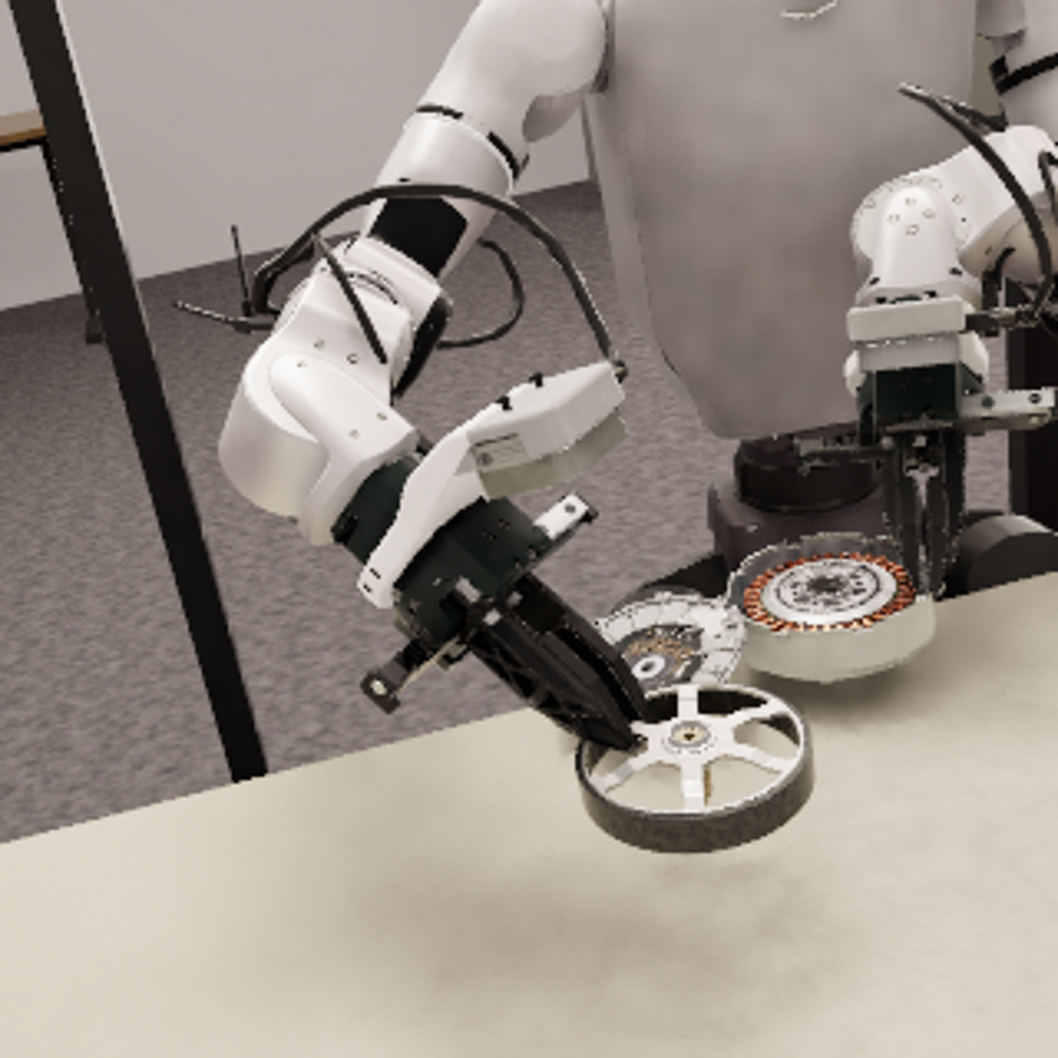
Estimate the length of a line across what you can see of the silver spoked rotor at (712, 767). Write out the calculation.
Real span ≈ 8.5 cm
Edge pixels: (576, 767), (815, 767)
Span in the image = 815 − 576 = 239 px
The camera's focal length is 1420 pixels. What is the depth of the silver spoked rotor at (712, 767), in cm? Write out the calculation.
Depth = focal length × real span / span in the image = 1420 × 8.5 / 239 = 50.5 cm
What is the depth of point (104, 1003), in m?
0.55
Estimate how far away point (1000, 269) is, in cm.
68.7
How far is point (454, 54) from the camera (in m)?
0.76
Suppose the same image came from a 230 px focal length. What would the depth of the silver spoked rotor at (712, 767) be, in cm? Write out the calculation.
Depth = focal length × real span / span in the image = 230 × 8.5 / 239 = 8.2 cm
